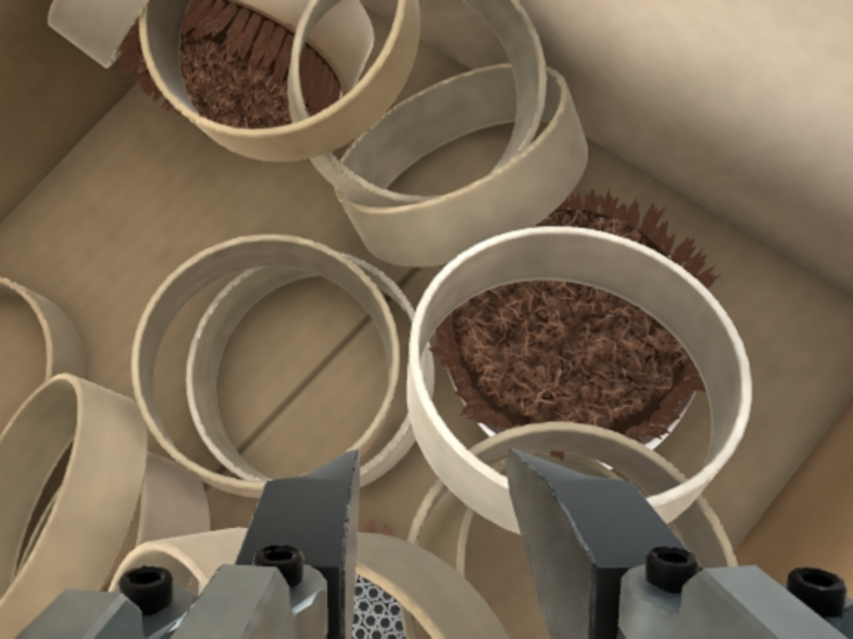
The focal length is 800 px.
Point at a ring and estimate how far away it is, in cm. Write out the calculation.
Location: (628, 453)
Edges: (493, 435), (681, 471)
Apparent size = sqrt((681 - 493)**2 + (471 - 435)**2) = 191 px
Actual size ~ 5.2 cm
Distance from the camera = focal length * actual size / apparent size = 800 * 5.2 / 191 = 21.8 cm
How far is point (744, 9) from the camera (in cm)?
21.1
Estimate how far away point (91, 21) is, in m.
0.259
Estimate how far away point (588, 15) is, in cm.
25.8
